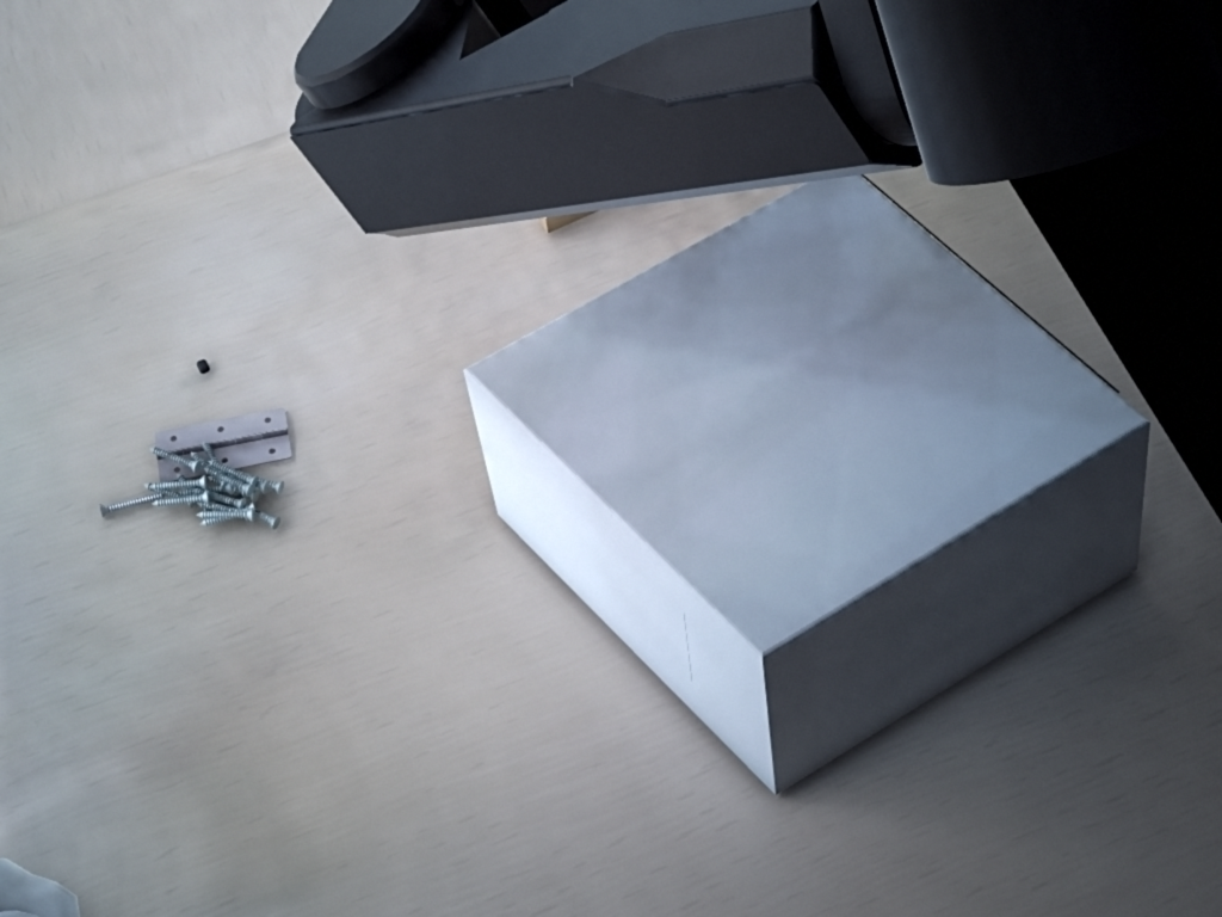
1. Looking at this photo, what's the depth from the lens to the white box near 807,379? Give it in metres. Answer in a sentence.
I'd say 1.49 meters.
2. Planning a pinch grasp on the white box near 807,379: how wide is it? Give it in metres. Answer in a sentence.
That'd be about 0.27 meters.
